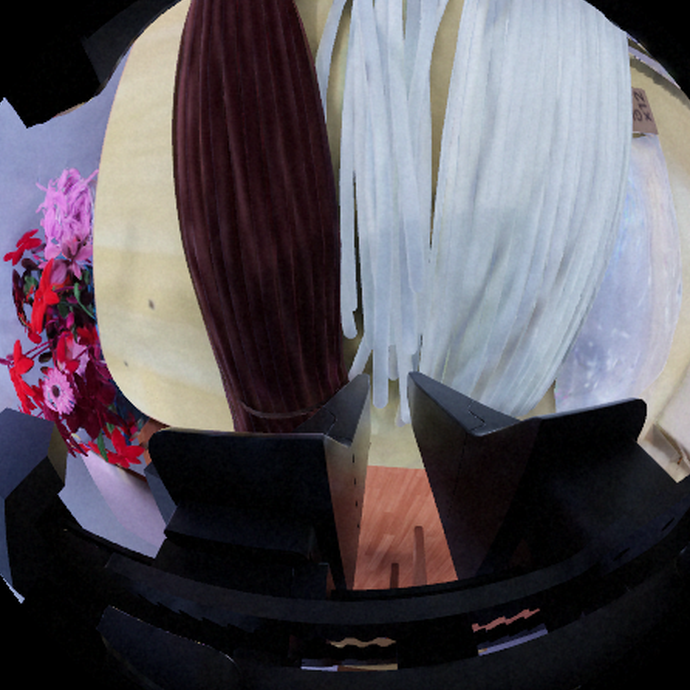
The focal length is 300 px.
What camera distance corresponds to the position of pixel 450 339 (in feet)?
0.34

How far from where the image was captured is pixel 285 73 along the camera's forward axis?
64mm

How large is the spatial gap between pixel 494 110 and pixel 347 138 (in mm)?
66

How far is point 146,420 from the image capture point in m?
0.61

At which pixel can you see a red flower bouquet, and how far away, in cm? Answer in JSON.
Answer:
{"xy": [98, 407], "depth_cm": 40.4}

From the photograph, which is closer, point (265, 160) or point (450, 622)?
point (450, 622)

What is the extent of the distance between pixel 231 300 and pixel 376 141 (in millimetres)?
76

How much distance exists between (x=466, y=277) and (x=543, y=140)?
0.05 m

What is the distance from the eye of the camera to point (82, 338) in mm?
429

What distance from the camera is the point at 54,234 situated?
1.200ft

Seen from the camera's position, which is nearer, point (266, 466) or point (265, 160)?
point (266, 466)

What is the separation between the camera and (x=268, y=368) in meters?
0.10

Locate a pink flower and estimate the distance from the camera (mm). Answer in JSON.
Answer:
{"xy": [76, 212], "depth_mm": 373}

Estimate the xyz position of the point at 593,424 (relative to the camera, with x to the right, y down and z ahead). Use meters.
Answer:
(0.038, 0.013, 0.034)

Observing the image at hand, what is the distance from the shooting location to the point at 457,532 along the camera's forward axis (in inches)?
2.39

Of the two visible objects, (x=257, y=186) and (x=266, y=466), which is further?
(x=257, y=186)

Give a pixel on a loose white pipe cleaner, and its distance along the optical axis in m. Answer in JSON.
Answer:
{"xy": [378, 356], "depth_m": 0.113}

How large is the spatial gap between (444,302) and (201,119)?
10.7cm

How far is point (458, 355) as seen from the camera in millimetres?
103

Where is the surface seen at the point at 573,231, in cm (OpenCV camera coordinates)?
(7.2, -3.6, 7.0)
